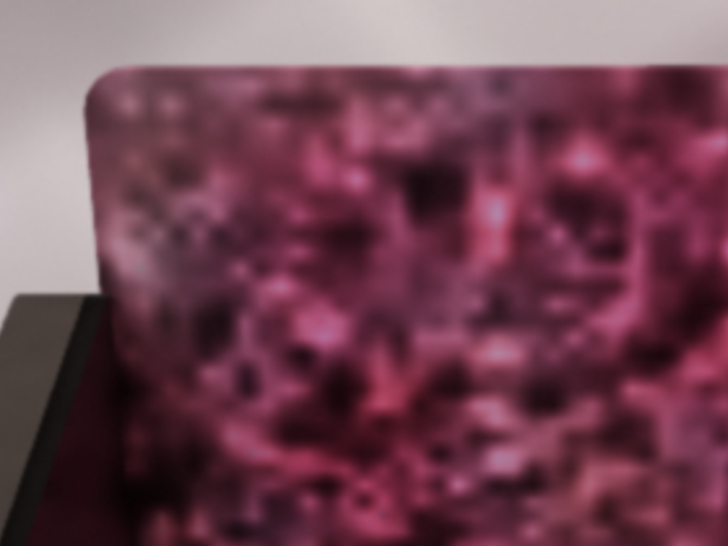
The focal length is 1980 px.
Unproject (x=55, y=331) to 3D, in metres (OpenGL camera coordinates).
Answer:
(-0.021, -0.004, -0.137)

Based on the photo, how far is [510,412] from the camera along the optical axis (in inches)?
5.73

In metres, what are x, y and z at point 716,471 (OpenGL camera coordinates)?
(0.026, -0.015, -0.147)

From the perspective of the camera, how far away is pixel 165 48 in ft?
0.76

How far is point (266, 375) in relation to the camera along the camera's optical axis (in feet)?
0.47

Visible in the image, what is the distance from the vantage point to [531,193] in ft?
0.45

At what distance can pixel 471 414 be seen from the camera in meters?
0.15

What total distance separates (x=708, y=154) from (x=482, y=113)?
1.6 cm

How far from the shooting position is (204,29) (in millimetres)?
231

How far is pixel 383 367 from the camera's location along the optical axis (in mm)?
144

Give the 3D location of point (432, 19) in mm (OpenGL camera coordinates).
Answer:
(8, 29, -226)

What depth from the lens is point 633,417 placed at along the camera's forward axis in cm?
14.5

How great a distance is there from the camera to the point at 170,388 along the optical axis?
14.6 centimetres
